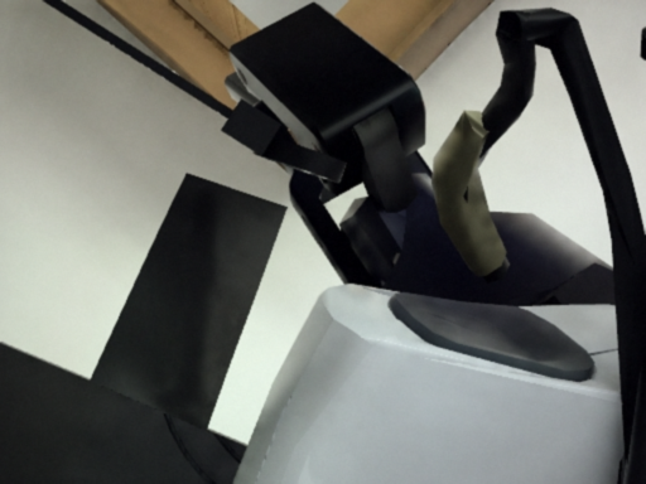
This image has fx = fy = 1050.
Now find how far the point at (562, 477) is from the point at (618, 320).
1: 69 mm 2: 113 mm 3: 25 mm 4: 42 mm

3

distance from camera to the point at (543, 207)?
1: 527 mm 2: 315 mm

1

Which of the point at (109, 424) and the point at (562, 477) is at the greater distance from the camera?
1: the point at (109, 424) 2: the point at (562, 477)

1

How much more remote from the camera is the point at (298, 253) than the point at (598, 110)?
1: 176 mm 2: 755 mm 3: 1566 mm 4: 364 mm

4

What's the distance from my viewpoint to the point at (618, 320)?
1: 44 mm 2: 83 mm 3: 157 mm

3

